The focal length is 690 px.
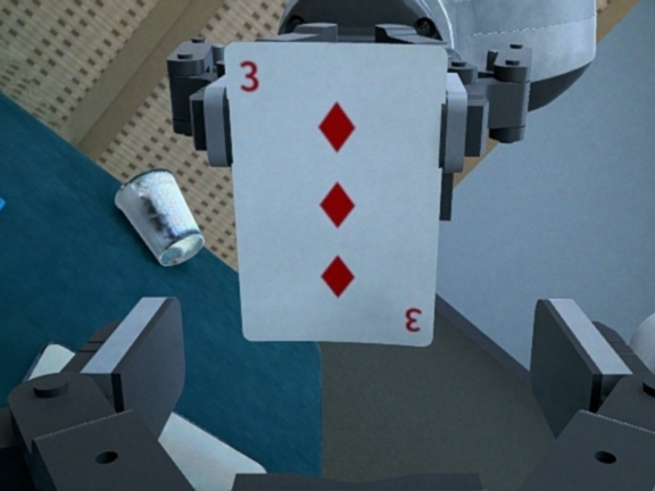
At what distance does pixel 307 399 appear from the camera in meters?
0.80

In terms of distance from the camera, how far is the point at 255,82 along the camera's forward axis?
0.18 meters

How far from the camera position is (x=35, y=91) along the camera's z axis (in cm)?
104.5

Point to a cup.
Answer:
(142, 194)

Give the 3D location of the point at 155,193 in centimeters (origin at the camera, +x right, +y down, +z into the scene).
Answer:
(-19.2, -5.8, 78.9)

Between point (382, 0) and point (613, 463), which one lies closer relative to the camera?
point (613, 463)

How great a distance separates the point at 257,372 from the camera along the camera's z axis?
771 mm

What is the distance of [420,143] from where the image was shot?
18.3 cm

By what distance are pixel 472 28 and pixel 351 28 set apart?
12.5 cm

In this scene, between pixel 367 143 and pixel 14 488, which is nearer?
pixel 14 488

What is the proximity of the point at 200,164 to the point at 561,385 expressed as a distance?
3.366 feet

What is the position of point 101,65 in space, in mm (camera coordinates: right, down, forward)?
(-329, -263, 1032)

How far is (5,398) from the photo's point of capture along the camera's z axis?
1.649ft

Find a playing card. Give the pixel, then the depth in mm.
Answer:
[359,249], 198 mm

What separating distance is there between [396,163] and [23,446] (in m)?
0.12

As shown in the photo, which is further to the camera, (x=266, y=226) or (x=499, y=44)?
(x=499, y=44)

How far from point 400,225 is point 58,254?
21.95 inches

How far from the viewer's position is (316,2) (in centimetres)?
28.7

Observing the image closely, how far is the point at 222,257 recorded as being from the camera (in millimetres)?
1194
